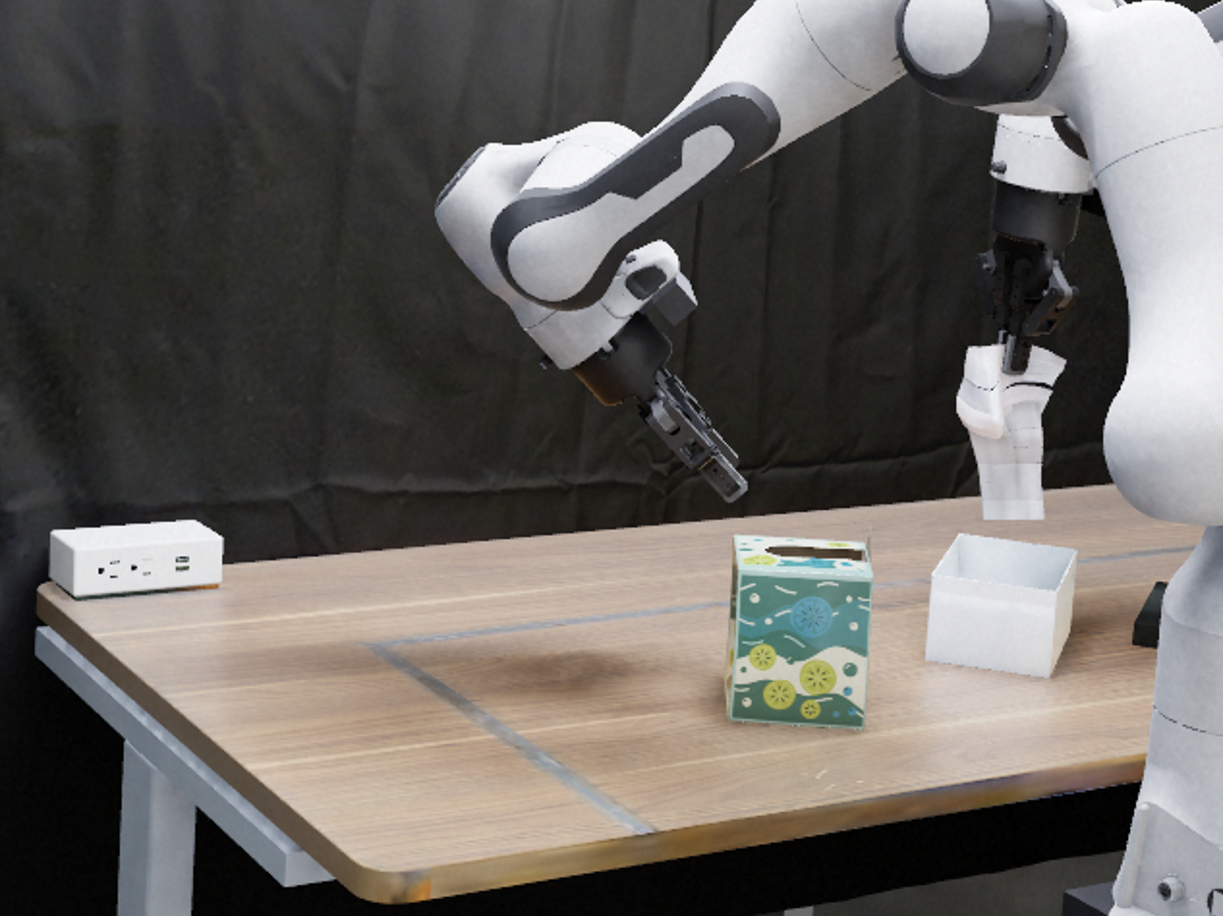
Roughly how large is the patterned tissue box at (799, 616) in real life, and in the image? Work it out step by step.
Physical size ≈ 16.1 cm
Endpoints: (793, 724), (804, 539)
Apparent size = √((804 − 793)² + (724 − 539)²) = 185 px
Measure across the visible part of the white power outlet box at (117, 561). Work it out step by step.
Physical size ≈ 15.4 cm
Endpoints: (50, 567), (222, 553)
Apparent size = √((222 − 50)² + (567 − 553)²) = 173 px
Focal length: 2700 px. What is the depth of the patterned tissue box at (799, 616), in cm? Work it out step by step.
Depth = focal length × physical size / apparent size = 2700 × 16.1 / 185 = 235.0 cm
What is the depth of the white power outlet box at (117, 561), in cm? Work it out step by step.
Depth = focal length × physical size / apparent size = 2700 × 15.4 / 173 = 240.3 cm
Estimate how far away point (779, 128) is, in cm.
196.2
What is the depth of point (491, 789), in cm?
200.4
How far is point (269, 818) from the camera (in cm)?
197.8
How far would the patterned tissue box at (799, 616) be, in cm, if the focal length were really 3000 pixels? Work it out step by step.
Depth = focal length × physical size / apparent size = 3000 × 16.1 / 185 = 261.1 cm
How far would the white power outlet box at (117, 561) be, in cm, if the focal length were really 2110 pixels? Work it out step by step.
Depth = focal length × physical size / apparent size = 2110 × 15.4 / 173 = 187.8 cm
